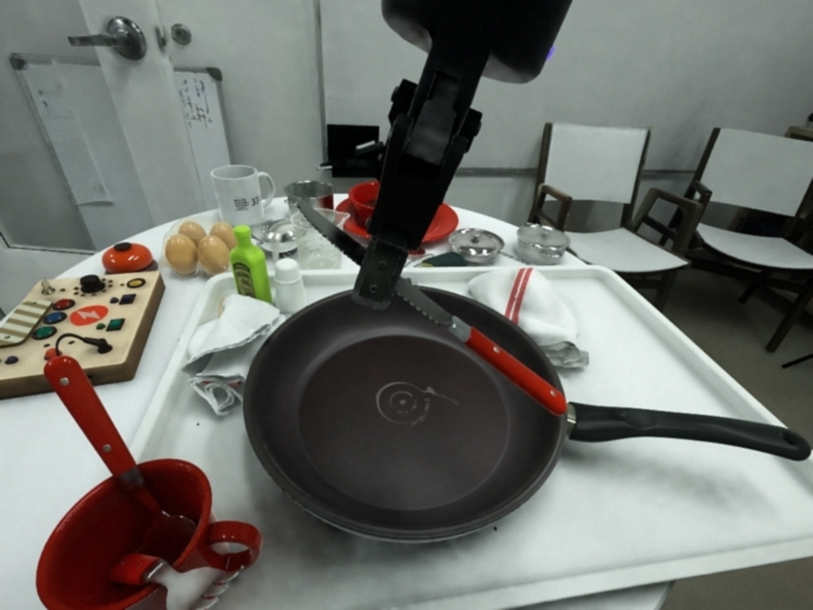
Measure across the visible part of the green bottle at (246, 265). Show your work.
Real size ≈ 4.3 cm
Edges: (231, 268), (265, 262)
Apparent size = √((265 - 231)² + (268 - 262)²) = 35 px
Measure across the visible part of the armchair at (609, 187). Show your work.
Real size ≈ 67.4 cm
Edges: (541, 143), (690, 240)
Apparent size = √((690 - 541)² + (240 - 143)²) = 178 px
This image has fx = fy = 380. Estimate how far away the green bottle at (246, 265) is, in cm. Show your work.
Distance = focal length · real size / apparent size = 380 · 4.3 / 35 = 46.7 cm
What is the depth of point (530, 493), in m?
0.294
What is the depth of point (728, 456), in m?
0.400
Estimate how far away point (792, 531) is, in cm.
34.1
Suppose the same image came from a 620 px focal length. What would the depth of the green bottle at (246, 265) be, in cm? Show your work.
Distance = focal length · real size / apparent size = 620 · 4.3 / 35 = 76.2 cm
